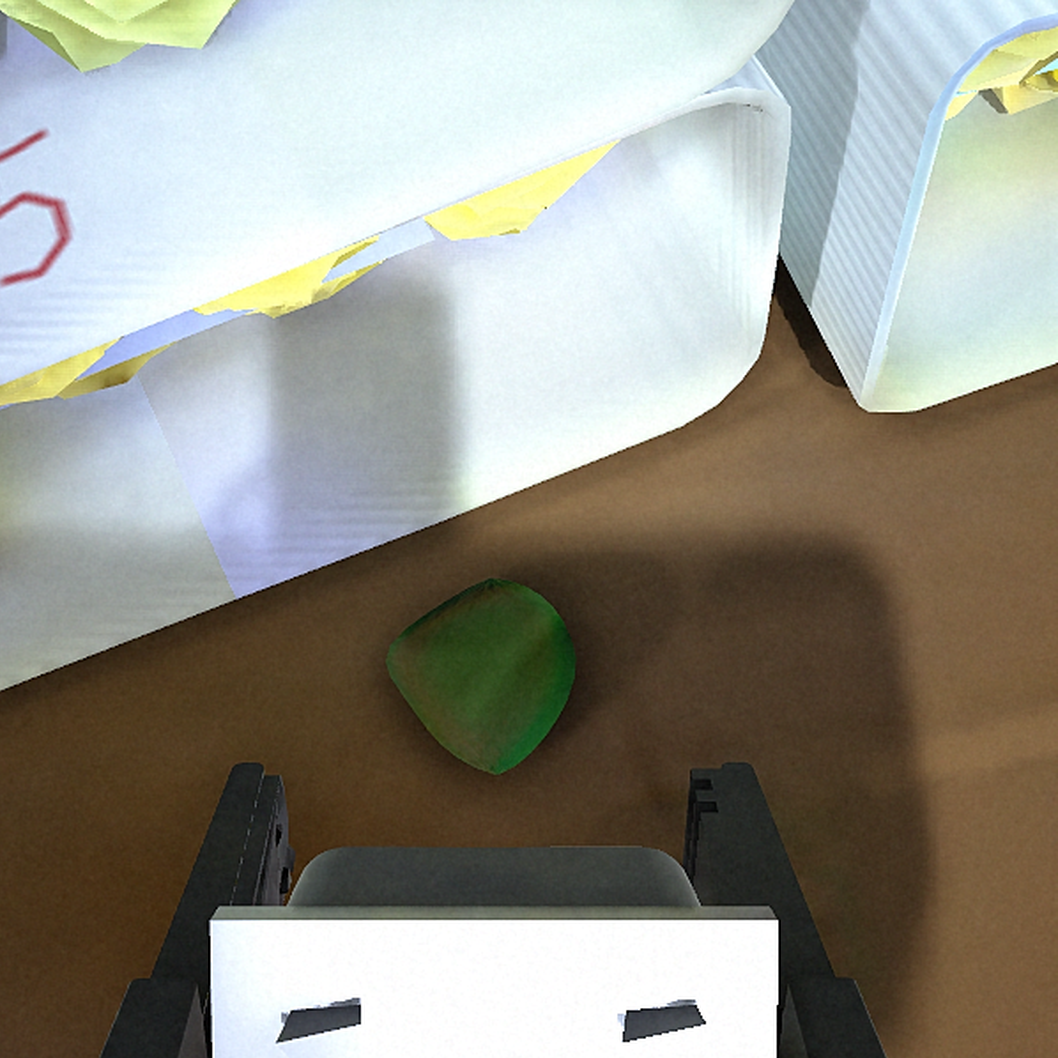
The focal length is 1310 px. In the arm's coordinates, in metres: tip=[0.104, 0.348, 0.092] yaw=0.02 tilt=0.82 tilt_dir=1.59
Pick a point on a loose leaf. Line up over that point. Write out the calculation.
Loose leaf: pixel (485, 643)
Spot straight below the gripper: (493, 856)
Gap right in the picture ≈ -0.001 m
Gap up in the picture ≈ 0.031 m
Picture right, in the arm's axes = (cos(yaw), sin(yaw)) = (cos(0.02), sin(0.02)) = (1.000, 0.020)
Picture up, in the arm's axes = (-sin(yaw), cos(yaw)) = (-0.020, 1.000)
Move = gap right · picture right + gap up · picture up = -0.001 · (1.000, 0.020) + 0.031 · (-0.020, 1.000) = (-0.002, 0.031) m
Goal = tip + move = (0.104, 0.348) + (-0.002, 0.031) = (0.102, 0.379) m
Distance to move = √((-0.002)² + 0.031²) = 0.031 m
Lined up already (within 0.02 m)? 0.031 ≥ 0.02, so no
